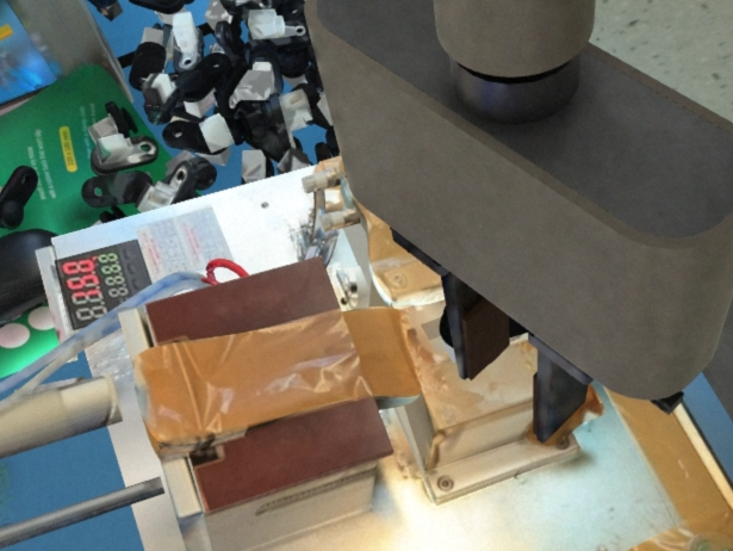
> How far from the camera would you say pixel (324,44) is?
324mm
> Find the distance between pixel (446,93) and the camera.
302mm
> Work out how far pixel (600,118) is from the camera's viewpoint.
289mm
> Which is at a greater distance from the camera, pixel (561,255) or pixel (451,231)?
pixel (451,231)
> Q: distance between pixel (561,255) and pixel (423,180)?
57mm
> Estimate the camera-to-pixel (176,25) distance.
834mm
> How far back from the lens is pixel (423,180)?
334mm
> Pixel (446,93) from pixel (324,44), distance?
45mm
